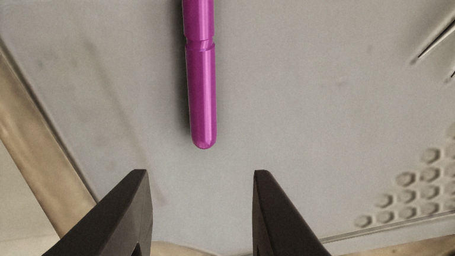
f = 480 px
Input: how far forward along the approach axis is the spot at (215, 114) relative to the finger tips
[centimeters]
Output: 3.4
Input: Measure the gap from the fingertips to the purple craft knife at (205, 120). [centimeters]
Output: 3.1
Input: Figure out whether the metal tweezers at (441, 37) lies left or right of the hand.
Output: right
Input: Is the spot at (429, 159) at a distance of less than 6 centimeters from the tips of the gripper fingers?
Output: no
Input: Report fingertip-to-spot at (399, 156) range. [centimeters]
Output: 7.4
